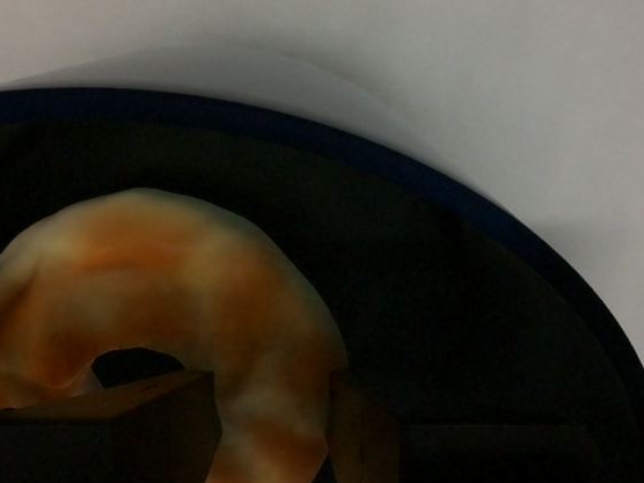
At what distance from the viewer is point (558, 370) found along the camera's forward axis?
0.354 feet

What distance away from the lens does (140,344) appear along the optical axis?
0.403 ft

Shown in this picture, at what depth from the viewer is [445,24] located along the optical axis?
5.16 inches

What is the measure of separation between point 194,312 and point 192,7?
75 mm

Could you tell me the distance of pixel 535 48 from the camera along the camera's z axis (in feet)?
0.444

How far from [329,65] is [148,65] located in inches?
2.75

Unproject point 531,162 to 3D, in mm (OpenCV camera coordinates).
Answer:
(60, -23, 150)

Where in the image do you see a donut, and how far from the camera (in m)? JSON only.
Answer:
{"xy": [112, 270], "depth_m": 0.114}

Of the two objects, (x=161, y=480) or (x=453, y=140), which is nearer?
(x=161, y=480)

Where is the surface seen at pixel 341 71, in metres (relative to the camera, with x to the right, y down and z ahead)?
(0.005, -0.045, 0.135)

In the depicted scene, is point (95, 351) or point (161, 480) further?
point (95, 351)

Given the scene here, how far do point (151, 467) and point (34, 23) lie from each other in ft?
0.359

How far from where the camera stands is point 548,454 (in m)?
0.075

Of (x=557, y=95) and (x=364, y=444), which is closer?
(x=364, y=444)

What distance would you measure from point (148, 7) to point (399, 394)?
0.107 metres

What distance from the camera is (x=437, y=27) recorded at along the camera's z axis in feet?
0.431

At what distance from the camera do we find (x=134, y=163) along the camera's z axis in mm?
140

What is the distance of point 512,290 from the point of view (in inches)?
4.72
